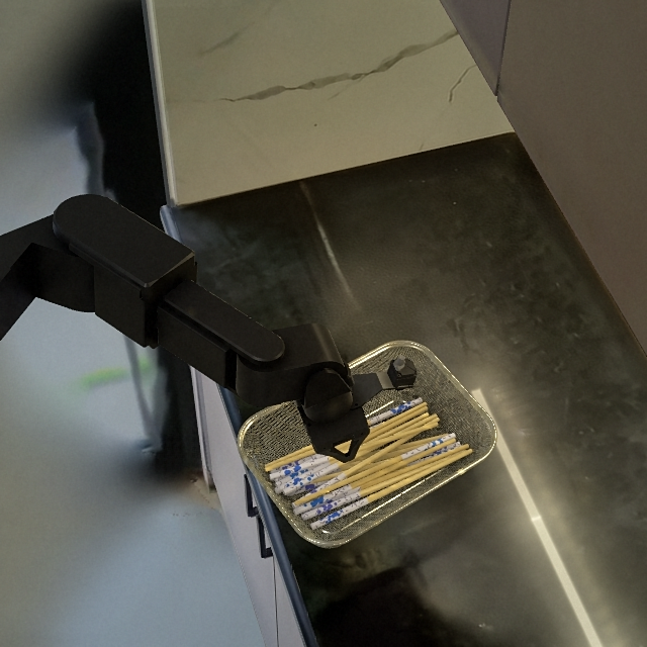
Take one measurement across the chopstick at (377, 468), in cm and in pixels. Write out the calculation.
Actual span ≈ 22.7 cm
Edge pixels: (294, 504), (454, 435)
Span in the image = √((454 − 294)² + (504 − 435)²) = 174 px
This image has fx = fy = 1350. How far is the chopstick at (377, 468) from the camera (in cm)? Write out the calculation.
Distance = focal length × actual span ÷ span in the image = 1350 × 22.7 ÷ 174 = 176.1 cm
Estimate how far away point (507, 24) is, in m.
1.235
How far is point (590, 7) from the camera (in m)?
1.060
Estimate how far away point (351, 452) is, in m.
1.574
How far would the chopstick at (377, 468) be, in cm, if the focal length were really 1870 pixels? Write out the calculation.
Distance = focal length × actual span ÷ span in the image = 1870 × 22.7 ÷ 174 = 244.0 cm
